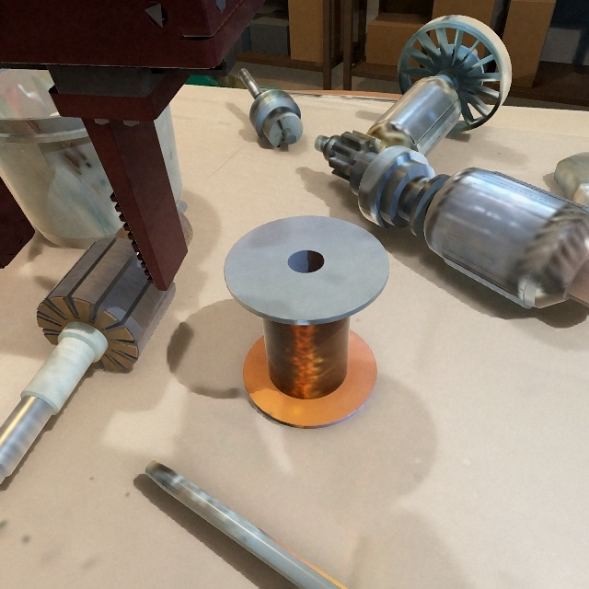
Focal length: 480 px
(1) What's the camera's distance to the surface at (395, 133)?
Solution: 0.310 meters
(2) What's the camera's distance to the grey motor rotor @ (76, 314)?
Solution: 0.199 meters
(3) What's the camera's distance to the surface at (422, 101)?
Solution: 0.324 meters
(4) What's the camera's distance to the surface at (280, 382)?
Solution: 0.201 meters
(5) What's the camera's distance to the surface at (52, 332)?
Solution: 0.212 meters
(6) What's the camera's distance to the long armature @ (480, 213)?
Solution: 0.227 meters
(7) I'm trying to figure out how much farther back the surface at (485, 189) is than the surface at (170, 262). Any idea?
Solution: 0.051 meters
